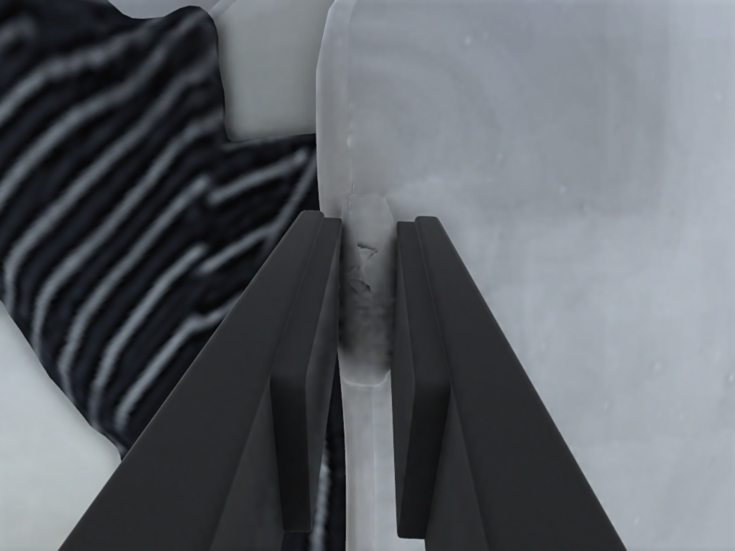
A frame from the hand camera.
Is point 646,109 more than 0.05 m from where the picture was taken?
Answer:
Yep
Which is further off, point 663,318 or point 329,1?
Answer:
Point 329,1
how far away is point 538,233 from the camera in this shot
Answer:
0.100 m
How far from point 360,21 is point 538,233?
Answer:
0.063 m
